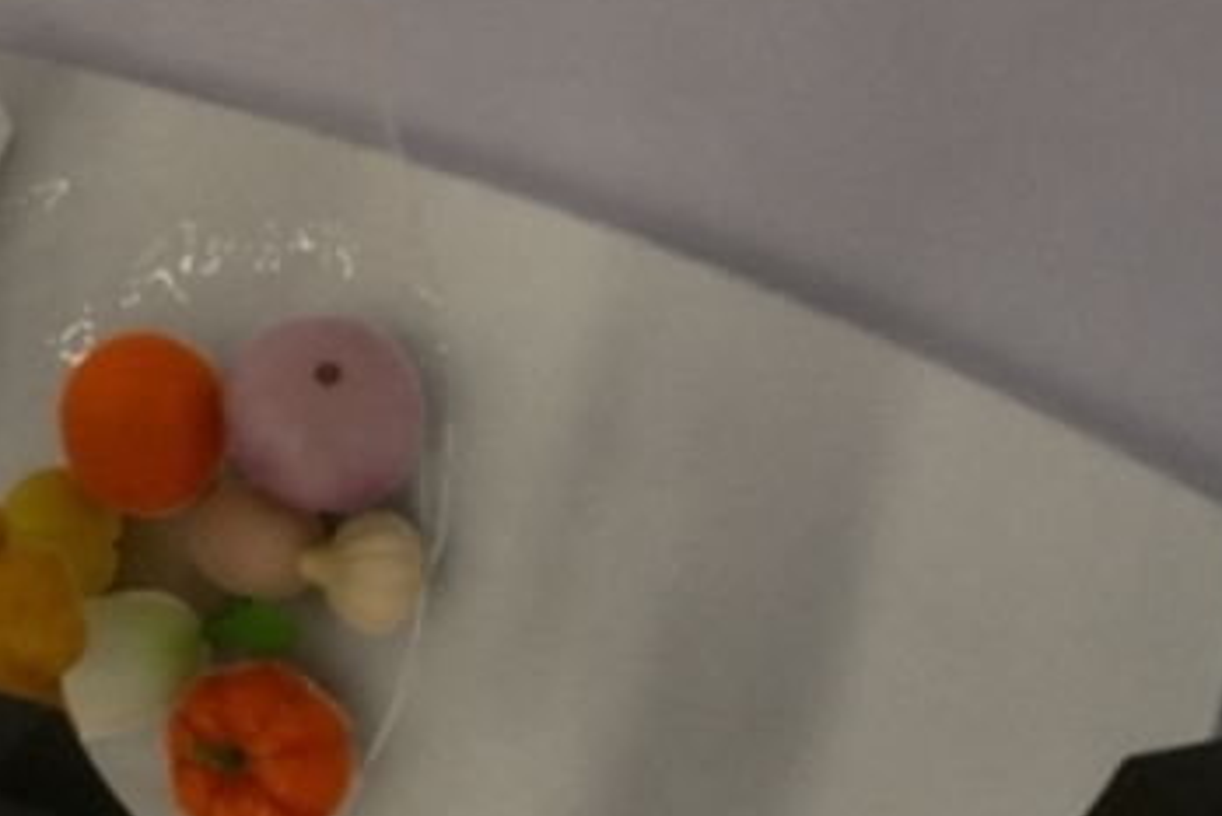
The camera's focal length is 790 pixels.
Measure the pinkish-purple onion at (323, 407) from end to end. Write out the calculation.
Physical span ≈ 7.4 cm
Endpoints: (323, 316), (323, 511)
Apparent span = 511 - 316 = 195 px
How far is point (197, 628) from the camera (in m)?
0.281
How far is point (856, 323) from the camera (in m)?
0.355
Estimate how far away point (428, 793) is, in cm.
29.1
